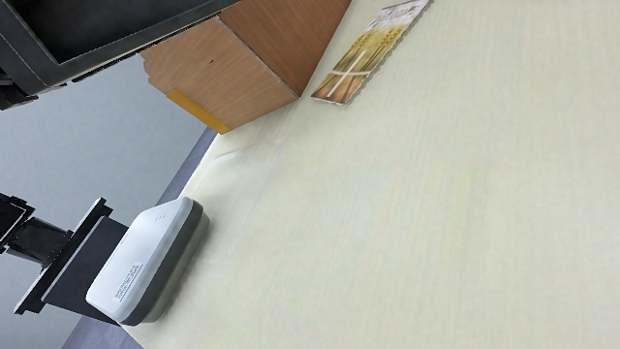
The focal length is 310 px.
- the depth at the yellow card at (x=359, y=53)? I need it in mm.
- 209 millimetres
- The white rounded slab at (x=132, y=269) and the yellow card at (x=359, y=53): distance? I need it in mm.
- 210 millimetres
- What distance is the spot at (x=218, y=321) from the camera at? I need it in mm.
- 149 millimetres
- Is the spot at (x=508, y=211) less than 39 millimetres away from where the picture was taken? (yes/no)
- No
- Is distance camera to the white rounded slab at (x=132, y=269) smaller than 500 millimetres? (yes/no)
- Yes
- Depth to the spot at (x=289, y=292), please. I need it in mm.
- 126 millimetres
